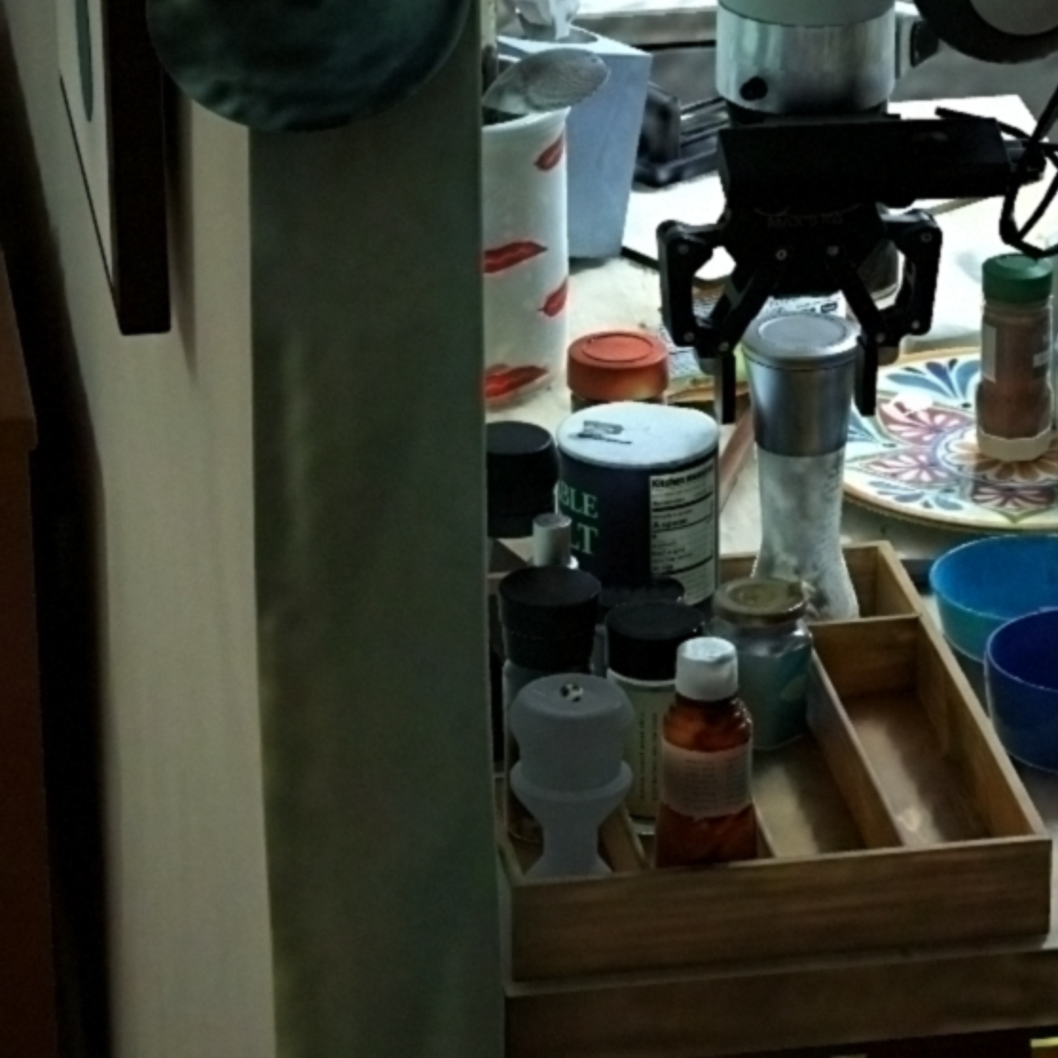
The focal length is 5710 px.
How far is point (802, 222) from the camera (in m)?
2.847
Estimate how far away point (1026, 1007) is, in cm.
277.7
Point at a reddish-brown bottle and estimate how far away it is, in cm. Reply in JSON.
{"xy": [693, 780], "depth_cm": 272.1}
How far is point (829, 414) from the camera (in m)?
2.956
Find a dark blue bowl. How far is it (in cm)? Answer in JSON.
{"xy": [1055, 702], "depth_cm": 291.3}
